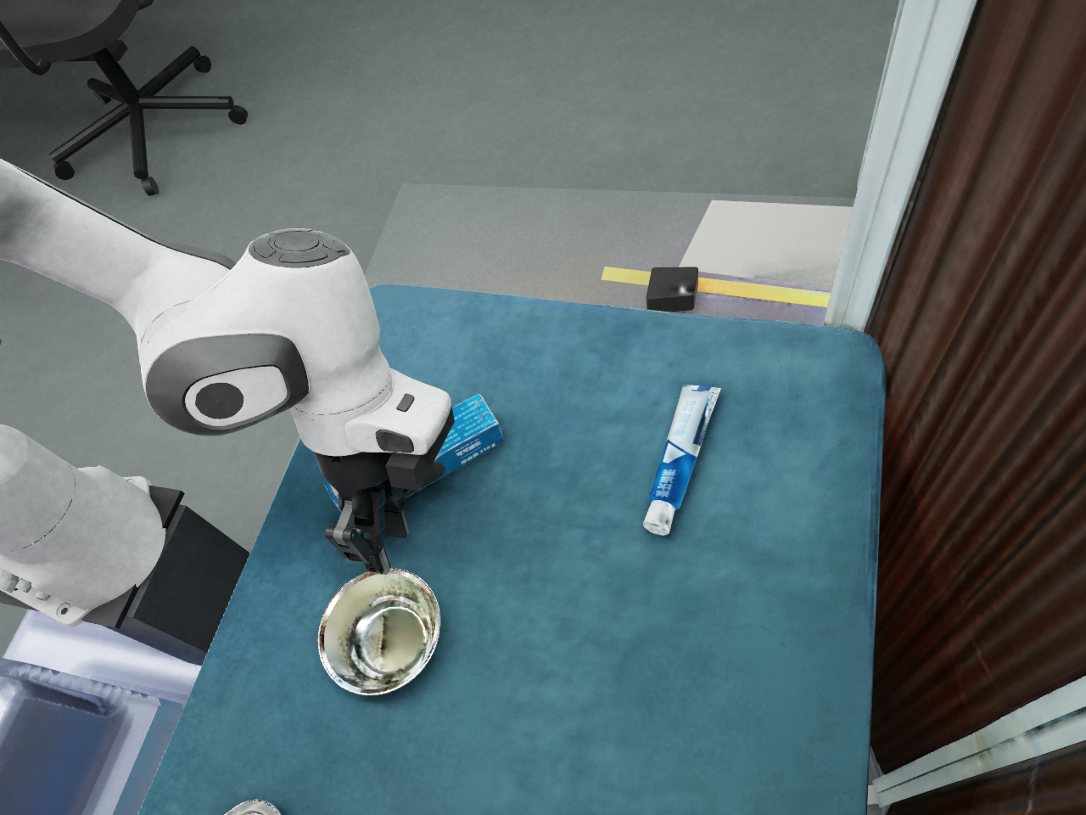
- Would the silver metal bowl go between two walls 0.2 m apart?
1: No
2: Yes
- 2
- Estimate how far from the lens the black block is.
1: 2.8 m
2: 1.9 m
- 2
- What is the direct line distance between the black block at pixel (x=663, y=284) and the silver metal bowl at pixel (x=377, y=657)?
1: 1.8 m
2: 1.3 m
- 2
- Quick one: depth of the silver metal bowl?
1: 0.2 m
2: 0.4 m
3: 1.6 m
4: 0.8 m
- 4
